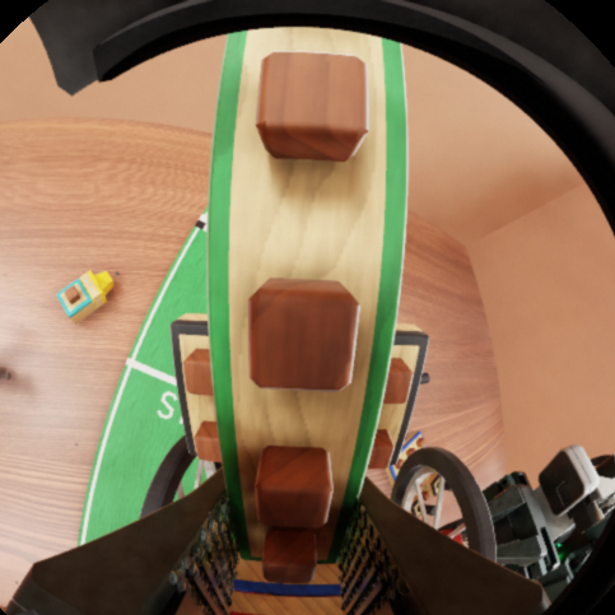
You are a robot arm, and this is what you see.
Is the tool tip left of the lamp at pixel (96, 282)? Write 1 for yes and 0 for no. 0
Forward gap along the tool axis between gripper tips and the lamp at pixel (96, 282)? Approximately 17.1 centimetres
